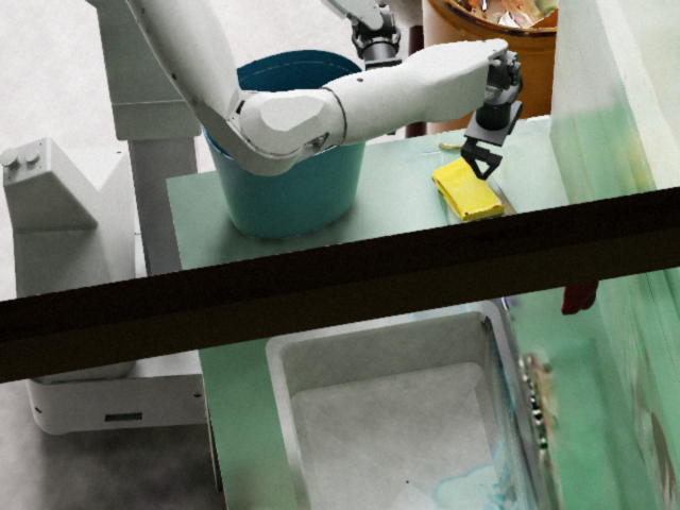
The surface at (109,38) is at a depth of 15.3 ft.
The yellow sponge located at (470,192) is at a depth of 15.2 ft.
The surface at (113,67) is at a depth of 15.5 ft.
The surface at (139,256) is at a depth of 17.9 ft.
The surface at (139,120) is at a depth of 16.0 ft.
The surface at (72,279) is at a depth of 17.1 ft.
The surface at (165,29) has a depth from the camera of 13.5 ft.
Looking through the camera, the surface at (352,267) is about 9.1 ft away.
